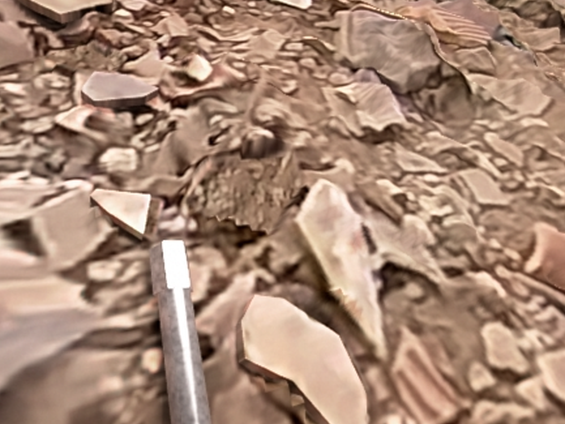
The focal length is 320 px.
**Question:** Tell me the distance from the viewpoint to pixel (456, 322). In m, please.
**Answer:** About 0.210 m.

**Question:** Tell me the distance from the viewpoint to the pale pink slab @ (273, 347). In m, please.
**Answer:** About 0.140 m.

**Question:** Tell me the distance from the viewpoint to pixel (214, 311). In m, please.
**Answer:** About 0.147 m.

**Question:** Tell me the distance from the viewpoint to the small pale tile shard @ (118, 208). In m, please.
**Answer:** About 0.146 m.

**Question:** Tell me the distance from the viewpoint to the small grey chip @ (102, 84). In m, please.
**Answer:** About 0.181 m.

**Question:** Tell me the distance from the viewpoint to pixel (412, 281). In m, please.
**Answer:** About 0.204 m.

